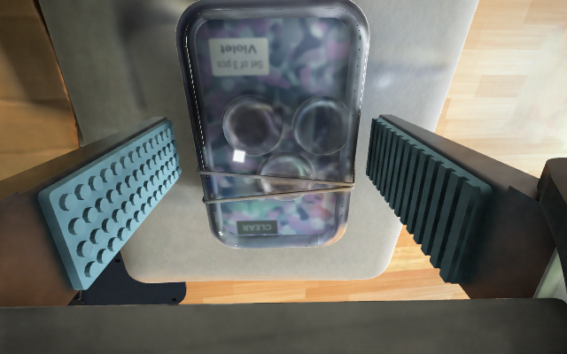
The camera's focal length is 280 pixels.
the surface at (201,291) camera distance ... 1147 mm
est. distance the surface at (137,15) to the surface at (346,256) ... 175 mm
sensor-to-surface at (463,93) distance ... 866 mm
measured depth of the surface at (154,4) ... 118 mm
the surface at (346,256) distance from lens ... 190 mm
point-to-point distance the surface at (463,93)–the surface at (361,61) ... 969 mm
